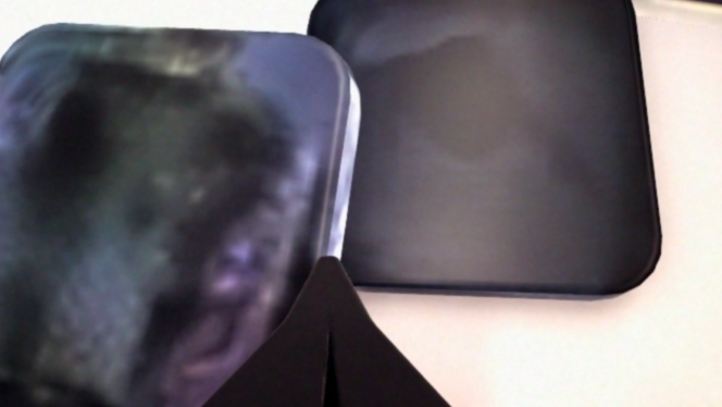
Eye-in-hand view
How far left/right must the TCP travel to sit in line with the surface at 575,378?
Options: 0.08 meters to the right | 0.08 meters to the left
0.08 meters to the right
How far left/right must the TCP travel to sit in line with the surface at 57,27?
Options: 0.09 meters to the left | 0.09 meters to the right
0.09 meters to the left
How far in the gripper's pointing direction does the surface at 57,27 lie beyond the fingertips?
Options: 0.03 meters | 0.06 meters
0.06 meters
How far forward must the end effector still travel before its fingertips draw even with the surface at 575,378?
Options: 0.02 meters | 0.01 meters
0.01 meters
